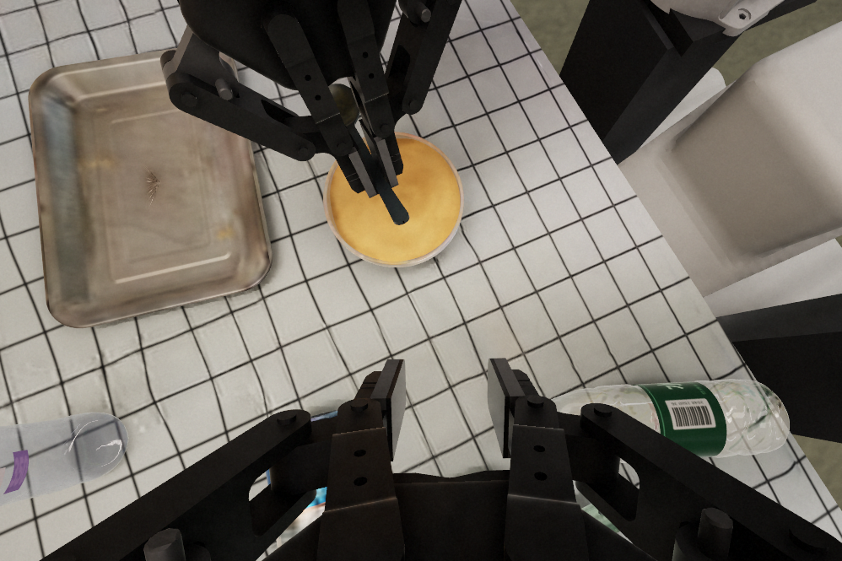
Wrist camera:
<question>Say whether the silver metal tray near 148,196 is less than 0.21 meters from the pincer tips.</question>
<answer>no</answer>
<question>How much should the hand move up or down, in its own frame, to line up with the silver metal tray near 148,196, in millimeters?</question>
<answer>up by 87 millimeters</answer>
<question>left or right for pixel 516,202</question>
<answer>right</answer>
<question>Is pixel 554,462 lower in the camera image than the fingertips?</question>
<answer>yes</answer>
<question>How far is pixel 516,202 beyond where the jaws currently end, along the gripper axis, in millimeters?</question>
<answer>245 millimeters</answer>
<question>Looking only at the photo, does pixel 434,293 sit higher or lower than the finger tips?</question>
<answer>higher</answer>
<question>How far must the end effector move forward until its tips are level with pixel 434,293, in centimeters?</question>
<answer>20.9 centimeters</answer>
